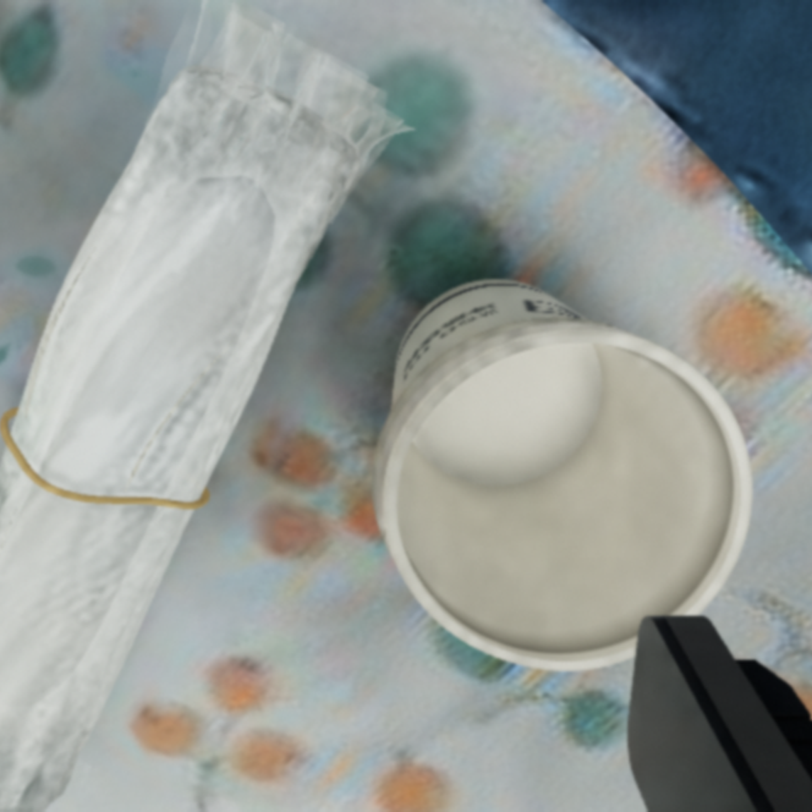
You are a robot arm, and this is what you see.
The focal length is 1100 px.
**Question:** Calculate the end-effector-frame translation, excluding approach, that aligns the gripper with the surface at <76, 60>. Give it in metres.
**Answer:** Shift 0.058 m to the left and 0.063 m up.

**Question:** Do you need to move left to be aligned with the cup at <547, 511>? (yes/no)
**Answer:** no

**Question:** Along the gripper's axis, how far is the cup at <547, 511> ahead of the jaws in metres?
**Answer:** Close to 0.141 m.

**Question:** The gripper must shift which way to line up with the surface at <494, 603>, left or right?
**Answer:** Looks like right.

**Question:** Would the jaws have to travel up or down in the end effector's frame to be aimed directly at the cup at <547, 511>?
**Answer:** In the tool frame, the vertical direction toward the cup at <547, 511> is down.

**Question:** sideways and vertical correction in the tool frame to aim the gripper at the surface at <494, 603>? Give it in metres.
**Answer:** To center the surface at <494, 603> on the tool axis, the gripper moves 0.045 m to the right and 0.052 m down.

